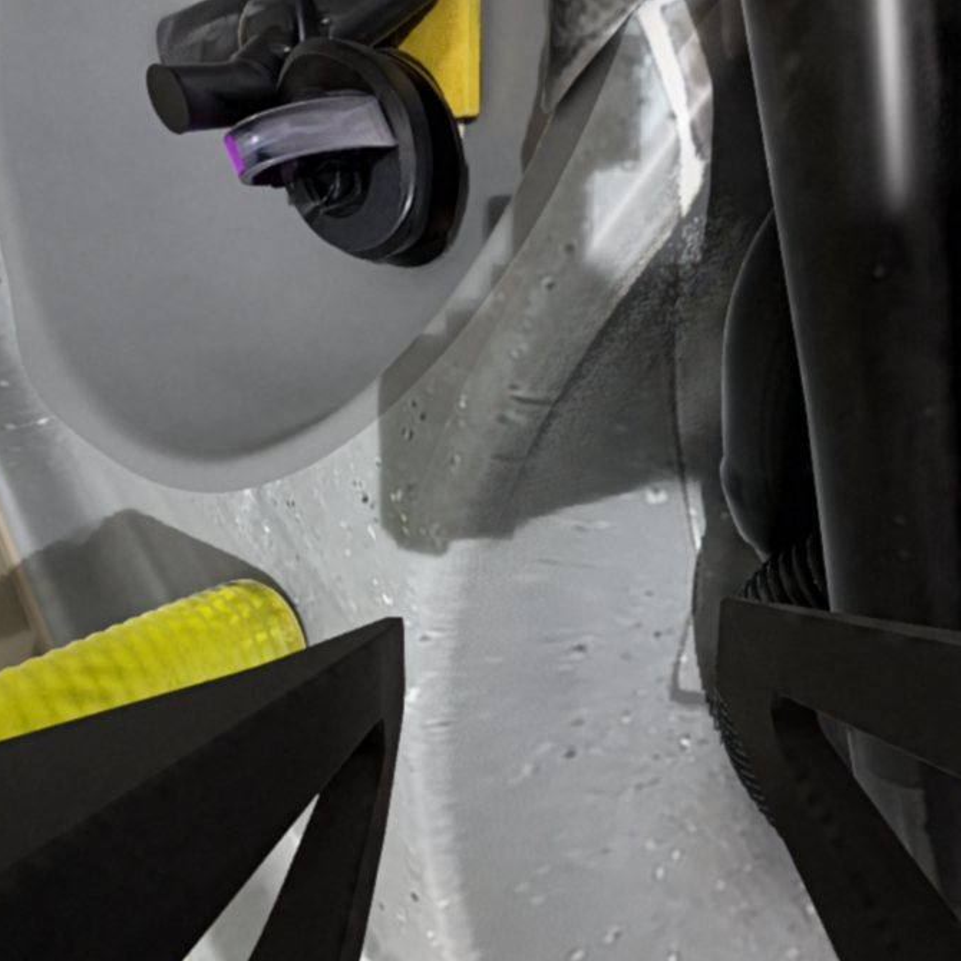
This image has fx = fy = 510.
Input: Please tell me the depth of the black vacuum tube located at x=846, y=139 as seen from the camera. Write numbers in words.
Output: ninety-one millimetres
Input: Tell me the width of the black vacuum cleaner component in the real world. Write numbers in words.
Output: one hundred forty-six millimetres
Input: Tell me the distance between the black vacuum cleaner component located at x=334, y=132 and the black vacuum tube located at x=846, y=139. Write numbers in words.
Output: two hundred eighty-six millimetres
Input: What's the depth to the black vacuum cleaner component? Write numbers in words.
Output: three hundred millimetres
